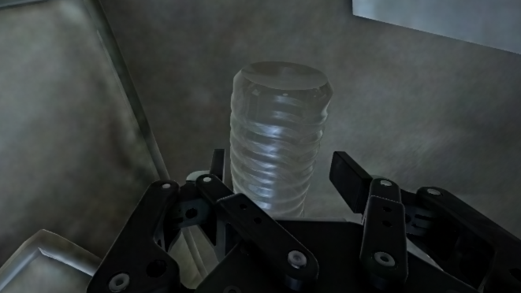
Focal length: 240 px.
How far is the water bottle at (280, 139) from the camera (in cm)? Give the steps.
True span ≈ 5.5 cm
Edge pixels: (230, 130), (319, 146)
Span in pixels = √((319 - 230)² + (146 - 130)²) = 90 px
Depth = focal length × true span / span in pixels = 240 × 5.5 / 90 = 14.7 cm
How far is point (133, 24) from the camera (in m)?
0.135
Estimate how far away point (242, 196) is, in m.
0.097
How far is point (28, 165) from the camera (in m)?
0.102
